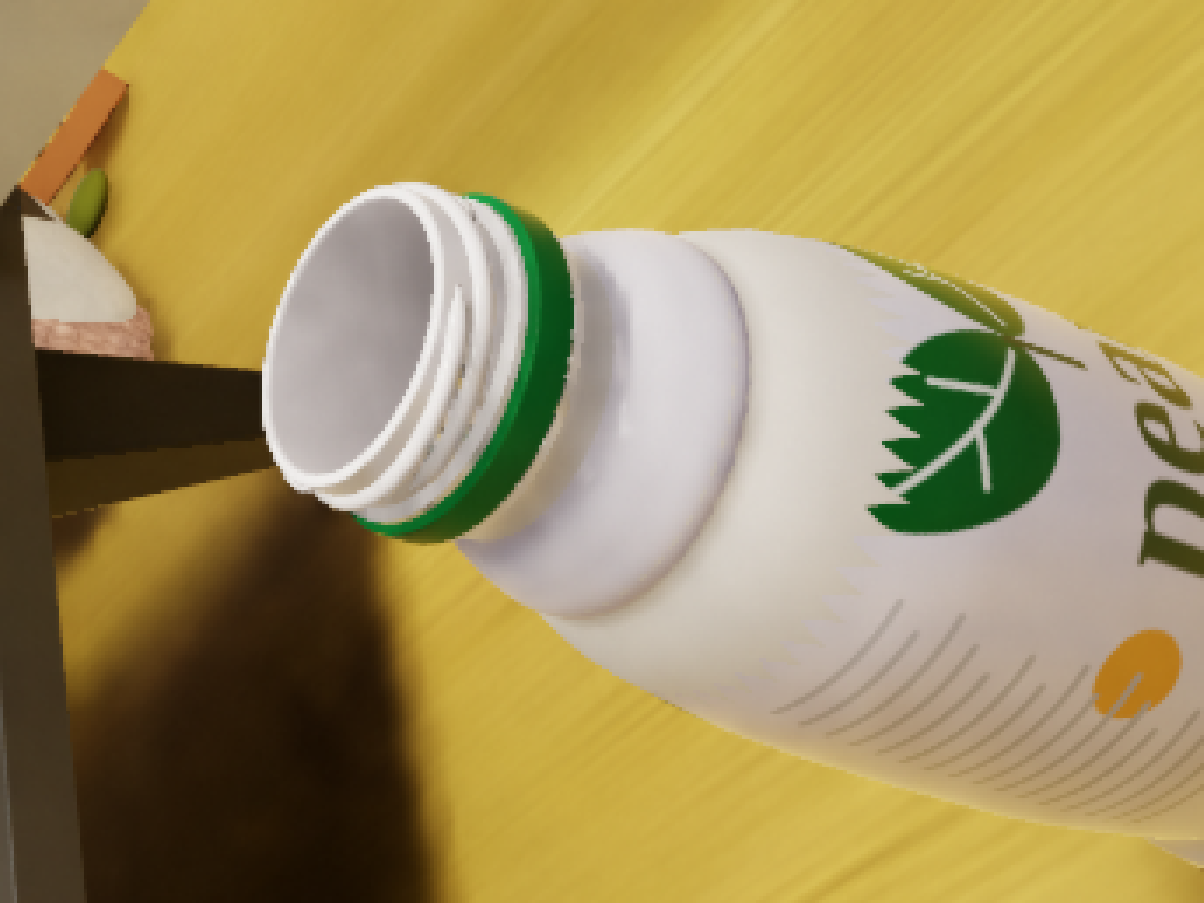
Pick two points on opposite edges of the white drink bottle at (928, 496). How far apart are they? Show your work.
Actual size ~ 6.2 cm
Edges: (833, 766), (1000, 292)
Apparent size = sqrt((1000 - 833)**2 + (766 - 292)**2) = 503 px
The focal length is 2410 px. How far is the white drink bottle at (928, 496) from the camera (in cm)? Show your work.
Distance = focal length * actual size / apparent size = 2410 * 6.2 / 503 = 29.7 cm
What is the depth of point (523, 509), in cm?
27.4
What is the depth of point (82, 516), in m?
0.78
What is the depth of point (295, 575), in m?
0.66
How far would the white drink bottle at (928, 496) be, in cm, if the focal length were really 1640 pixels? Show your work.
Distance = focal length * actual size / apparent size = 1640 * 6.2 / 503 = 20.2 cm
